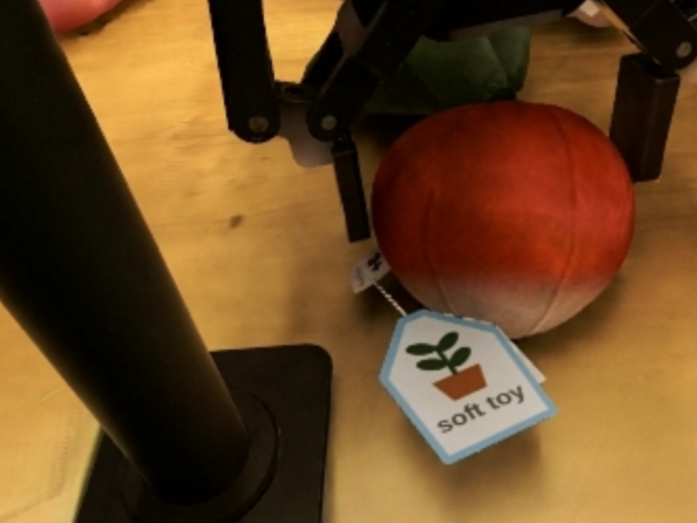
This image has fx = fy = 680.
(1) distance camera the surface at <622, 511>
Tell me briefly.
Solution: Somewhere near 19 centimeters.
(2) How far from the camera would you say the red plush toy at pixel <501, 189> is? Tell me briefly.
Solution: Somewhere near 19 centimeters.
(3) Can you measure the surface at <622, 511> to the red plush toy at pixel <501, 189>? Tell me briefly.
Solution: Close to 9 centimeters.
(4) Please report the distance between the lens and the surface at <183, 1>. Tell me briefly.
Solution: I'd say 41 centimeters.
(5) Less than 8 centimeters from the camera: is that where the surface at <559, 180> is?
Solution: Nope
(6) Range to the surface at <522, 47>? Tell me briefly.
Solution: Maybe 28 centimeters.
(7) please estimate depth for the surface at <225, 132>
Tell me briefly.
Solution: 32 centimeters, roughly.
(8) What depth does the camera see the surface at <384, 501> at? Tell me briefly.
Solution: Roughly 20 centimeters from the viewpoint.
